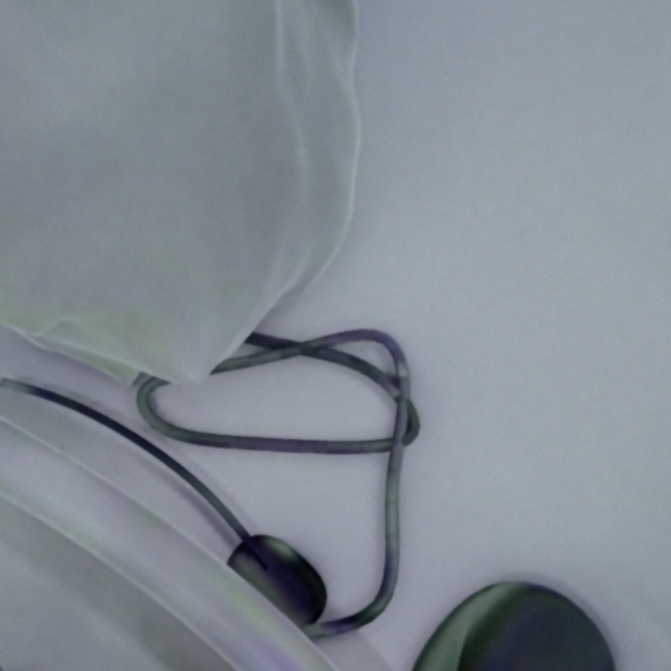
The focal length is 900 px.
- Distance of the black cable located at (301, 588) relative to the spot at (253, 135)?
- 0.197 meters
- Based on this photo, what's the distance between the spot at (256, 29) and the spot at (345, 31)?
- 0.126 meters
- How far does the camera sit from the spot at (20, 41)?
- 0.271 meters
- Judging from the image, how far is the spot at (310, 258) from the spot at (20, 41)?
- 0.164 meters
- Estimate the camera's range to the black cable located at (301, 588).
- 0.394 meters
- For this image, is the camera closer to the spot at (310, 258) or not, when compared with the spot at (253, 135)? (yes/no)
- no
